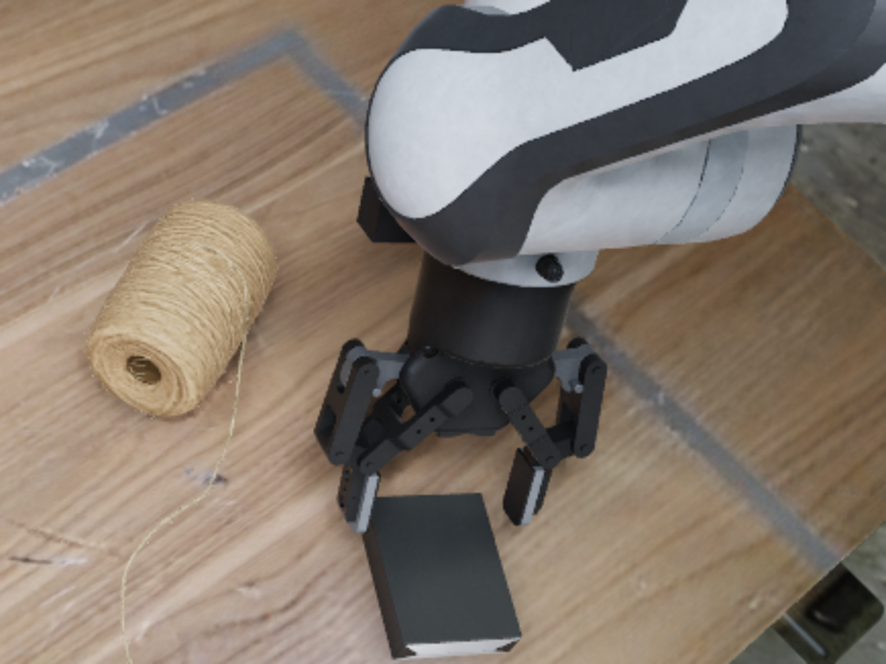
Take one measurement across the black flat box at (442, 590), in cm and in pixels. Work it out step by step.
Real size ≈ 9.1 cm
Edge pixels: (419, 495), (459, 655)
Size in the image = sqrt((459 - 419)^2 + (655 - 495)^2) = 165 px
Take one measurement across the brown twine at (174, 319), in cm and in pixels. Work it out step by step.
Real size ≈ 12.1 cm
Edge pixels: (122, 401), (243, 212)
Size in the image = sqrt((243 - 122)^2 + (401 - 212)^2) = 224 px
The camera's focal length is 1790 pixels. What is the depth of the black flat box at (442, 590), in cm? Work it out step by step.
Depth = focal length * real size / size in the image = 1790 * 9.1 / 165 = 98.7 cm
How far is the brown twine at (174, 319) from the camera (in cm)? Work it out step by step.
Depth = focal length * real size / size in the image = 1790 * 12.1 / 224 = 96.7 cm
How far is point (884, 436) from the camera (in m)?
1.09
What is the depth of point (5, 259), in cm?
99.7
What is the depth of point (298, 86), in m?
1.12
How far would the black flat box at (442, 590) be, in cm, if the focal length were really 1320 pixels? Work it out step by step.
Depth = focal length * real size / size in the image = 1320 * 9.1 / 165 = 72.8 cm
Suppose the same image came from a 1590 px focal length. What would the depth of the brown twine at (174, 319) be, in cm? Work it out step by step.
Depth = focal length * real size / size in the image = 1590 * 12.1 / 224 = 85.9 cm
